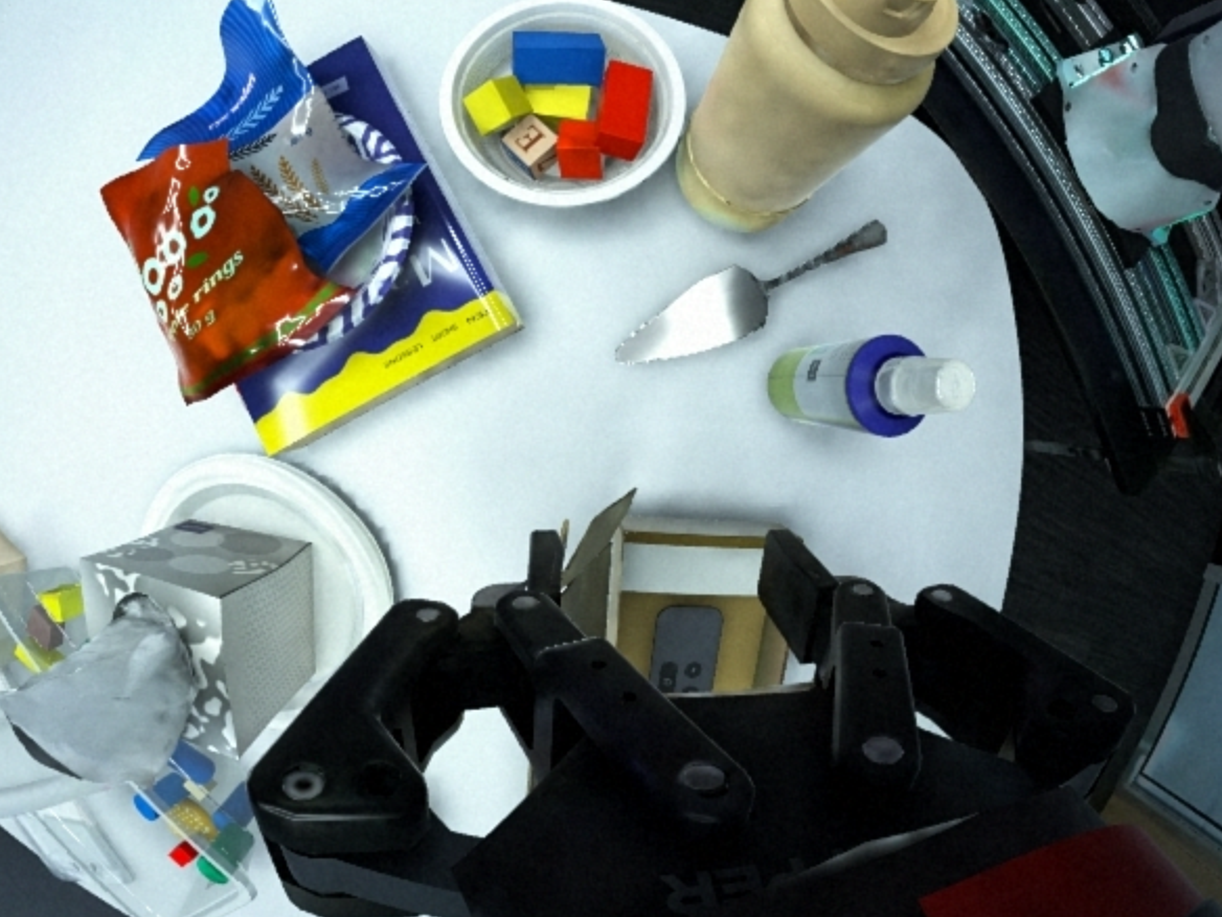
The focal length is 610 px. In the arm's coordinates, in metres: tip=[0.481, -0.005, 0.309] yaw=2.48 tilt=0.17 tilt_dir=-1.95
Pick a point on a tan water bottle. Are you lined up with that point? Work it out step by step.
Tan water bottle: at (729, 151)
Where the gripper would land: (608, 455)
Error right in the picture ≈ 0.054 m
Error up in the picture ≈ 0.174 m
Picture right, in the arm's axes = (cos(yaw), sin(yaw)) = (cos(2.48), sin(2.48)) = (-0.789, 0.614)
Picture up, in the arm's axes = (-sin(yaw), cos(yaw)) = (-0.614, -0.789)
Move = error right × picture right + error up × picture up = 0.054 × (-0.789, 0.614) + 0.174 × (-0.614, -0.789) = (-0.149, -0.104) m
Goal = tip + move = (0.481, -0.005) + (-0.149, -0.104) = (0.332, -0.109) m
Length of the move = √((-0.149)² + (-0.104)²) = 0.182 m
Lined up (within 0.02 m)? 0.182 ≥ 0.02, so no
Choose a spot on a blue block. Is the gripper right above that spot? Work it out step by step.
Blue block: at (526, 65)
Where the gripper would land: (608, 455)
Error right in the picture ≈ -0.061 m
Error up in the picture ≈ 0.251 m
Picture right, in the arm's axes = (cos(yaw), sin(yaw)) = (cos(2.48), sin(2.48)) = (-0.789, 0.614)
Picture up, in the arm's axes = (-sin(yaw), cos(yaw)) = (-0.614, -0.789)
Move = error right × picture right + error up × picture up = -0.061 × (-0.789, 0.614) + 0.251 × (-0.614, -0.789) = (-0.106, -0.235) m
Goal = tip + move = (0.481, -0.005) + (-0.106, -0.235) = (0.375, -0.240) m
Length of the move = √((-0.106)² + (-0.235)²) = 0.258 m
Lined up (within 0.02 m)? 0.258 ≥ 0.02, so no
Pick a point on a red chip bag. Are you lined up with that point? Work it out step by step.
Red chip bag: at (204, 241)
Where the gripper would land: (608, 455)
Error right in the picture ≈ -0.226 m
Error up in the picture ≈ 0.117 m
Picture right, in the arm's axes = (cos(yaw), sin(yaw)) = (cos(2.48), sin(2.48)) = (-0.789, 0.614)
Picture up, in the arm's axes = (-sin(yaw), cos(yaw)) = (-0.614, -0.789)
Move = error right × picture right + error up × picture up = -0.226 × (-0.789, 0.614) + 0.117 × (-0.614, -0.789) = (0.106, -0.231) m
Goal = tip + move = (0.481, -0.005) + (0.106, -0.231) = (0.587, -0.236) m
Length of the move = √(0.106² + (-0.231)²) = 0.254 m
Lined up (within 0.02 m)? 0.254 ≥ 0.02, so no
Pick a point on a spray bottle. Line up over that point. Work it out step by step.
Spray bottle: at (867, 407)
Where the gripper would land: (608, 455)
Error right in the picture ≈ 0.116 m
Error up in the picture ≈ 0.041 m
Picture right, in the arm's axes = (cos(yaw), sin(yaw)) = (cos(2.48), sin(2.48)) = (-0.789, 0.614)
Picture up, in the arm's axes = (-sin(yaw), cos(yaw)) = (-0.614, -0.789)
Move = error right × picture right + error up × picture up = 0.116 × (-0.789, 0.614) + 0.041 × (-0.614, -0.789) = (-0.117, 0.039) m
Goal = tip + move = (0.481, -0.005) + (-0.117, 0.039) = (0.364, 0.034) m
Length of the move = √((-0.117)² + 0.039²) = 0.123 m
Lined up before the move (within 0.02 m)? 0.123 ≥ 0.02, so no
